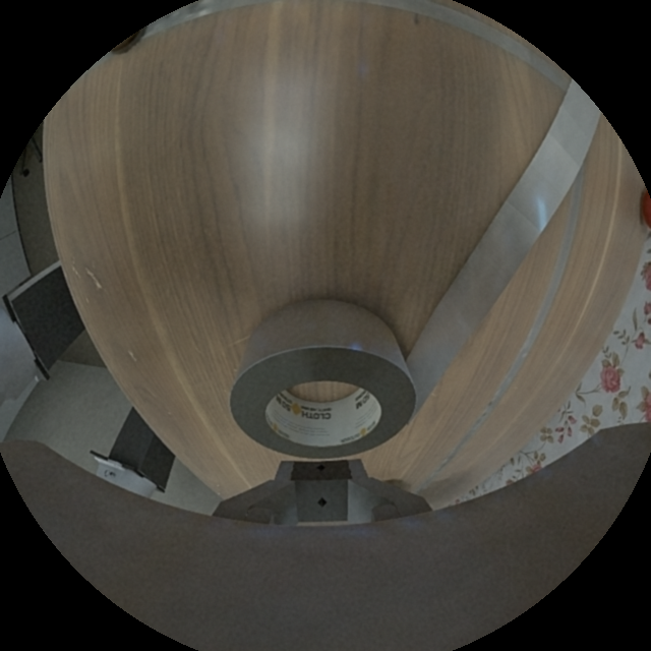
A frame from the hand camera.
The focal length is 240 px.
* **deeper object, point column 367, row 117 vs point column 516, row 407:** point column 516, row 407
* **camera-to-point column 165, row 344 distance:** 0.175 meters
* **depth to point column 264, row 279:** 0.148 meters
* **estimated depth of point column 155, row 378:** 0.200 meters
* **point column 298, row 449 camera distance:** 0.177 meters
